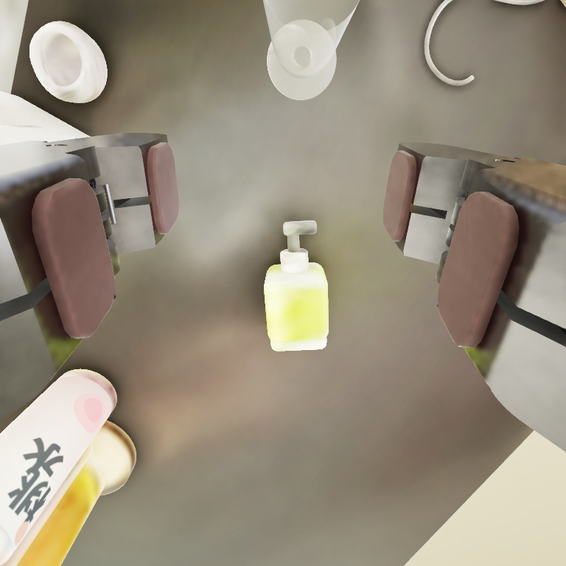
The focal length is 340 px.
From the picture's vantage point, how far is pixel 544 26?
0.845 ft

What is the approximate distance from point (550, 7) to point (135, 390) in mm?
502

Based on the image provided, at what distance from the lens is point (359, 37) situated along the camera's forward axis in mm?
262

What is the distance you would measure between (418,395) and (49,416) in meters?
0.36

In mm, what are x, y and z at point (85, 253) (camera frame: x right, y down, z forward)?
(-39, -6, 68)

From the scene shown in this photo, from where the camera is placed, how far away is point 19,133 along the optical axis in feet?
0.64

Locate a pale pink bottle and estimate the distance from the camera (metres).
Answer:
(40, 429), 0.285 metres

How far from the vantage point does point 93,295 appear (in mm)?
71

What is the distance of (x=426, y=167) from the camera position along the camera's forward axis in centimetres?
10.5

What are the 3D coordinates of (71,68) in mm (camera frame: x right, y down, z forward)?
(-166, -169, 268)

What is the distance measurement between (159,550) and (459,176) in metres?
0.59

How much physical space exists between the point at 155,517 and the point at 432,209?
0.52 metres

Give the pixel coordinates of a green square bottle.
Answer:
(301, 324)

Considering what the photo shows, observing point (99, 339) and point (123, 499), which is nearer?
point (99, 339)

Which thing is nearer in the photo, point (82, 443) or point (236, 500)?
point (82, 443)

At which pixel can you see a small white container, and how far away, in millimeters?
(53, 54), 262 millimeters

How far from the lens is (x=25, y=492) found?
0.25 metres

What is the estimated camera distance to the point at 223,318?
34.6cm

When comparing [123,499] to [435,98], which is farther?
[123,499]

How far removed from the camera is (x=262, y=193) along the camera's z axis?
0.30m
